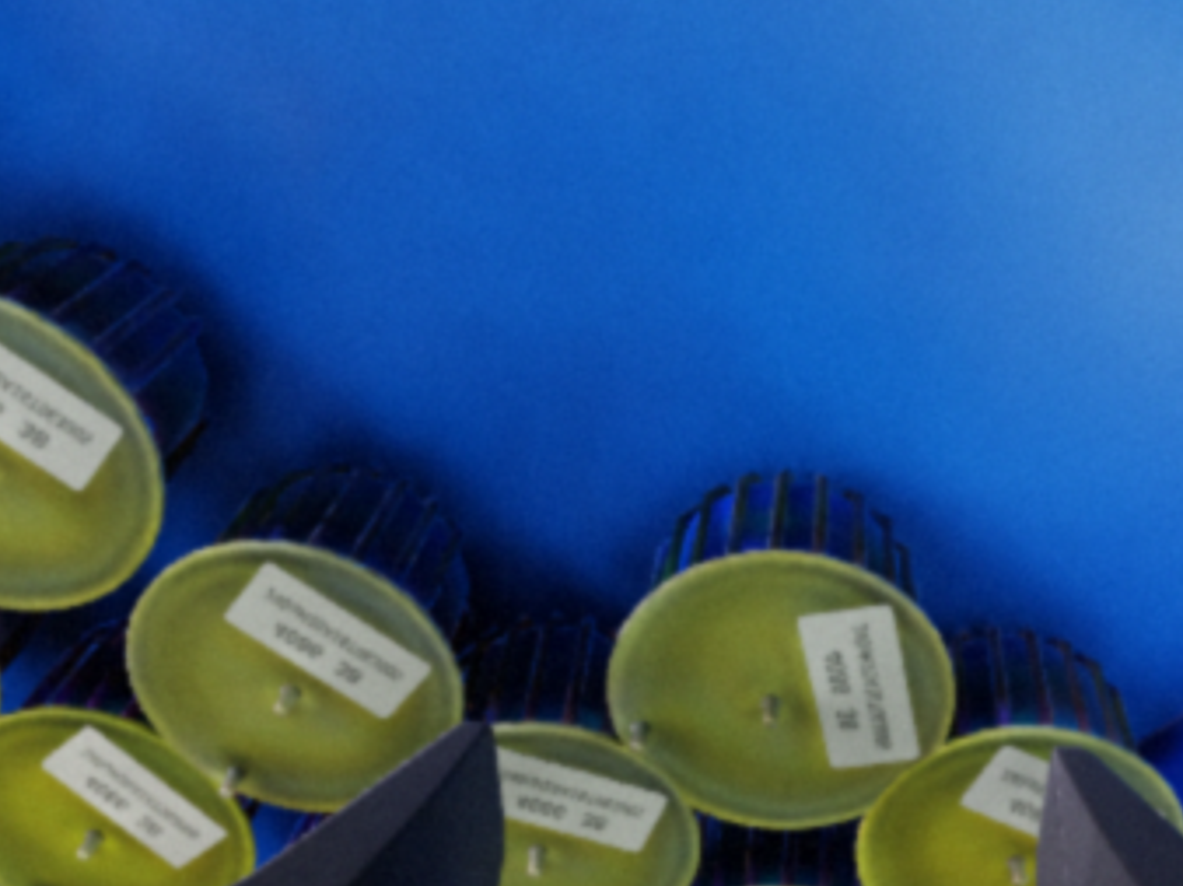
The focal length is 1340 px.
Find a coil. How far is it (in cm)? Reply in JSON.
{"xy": [796, 656], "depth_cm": 13.6}
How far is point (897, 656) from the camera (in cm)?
13.5
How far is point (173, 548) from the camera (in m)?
0.167
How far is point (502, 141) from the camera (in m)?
0.138
